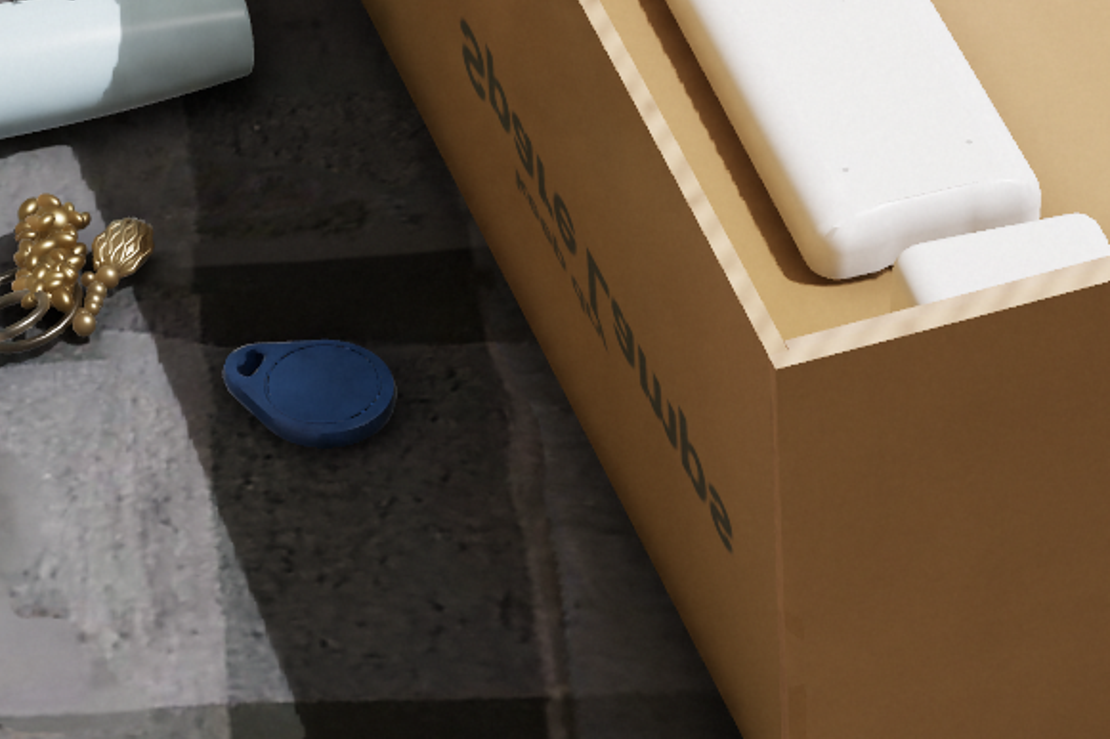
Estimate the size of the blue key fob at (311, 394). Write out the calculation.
Real span ≈ 3.1 cm
Edge pixels: (231, 394), (397, 394)
Span in pixels = 397 − 231 = 166 px
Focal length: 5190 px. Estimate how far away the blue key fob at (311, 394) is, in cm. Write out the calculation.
Distance from the camera = focal length × real span ÷ span in pixels = 5190 × 3.1 ÷ 166 = 96.9 cm
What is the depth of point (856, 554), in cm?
83.7
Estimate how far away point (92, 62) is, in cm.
101.6
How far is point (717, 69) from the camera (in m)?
1.013
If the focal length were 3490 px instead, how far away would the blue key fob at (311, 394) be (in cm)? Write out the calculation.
Distance from the camera = focal length × real span ÷ span in pixels = 3490 × 3.1 ÷ 166 = 65.2 cm
